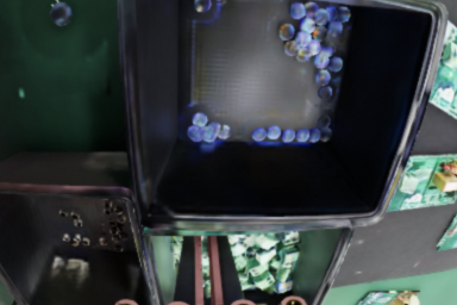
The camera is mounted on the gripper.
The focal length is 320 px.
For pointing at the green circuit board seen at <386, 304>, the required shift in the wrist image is down.
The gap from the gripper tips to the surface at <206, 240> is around 40 mm.
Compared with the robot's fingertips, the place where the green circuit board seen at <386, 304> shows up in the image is lower.
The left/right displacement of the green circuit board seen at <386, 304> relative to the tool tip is 205 mm to the right.
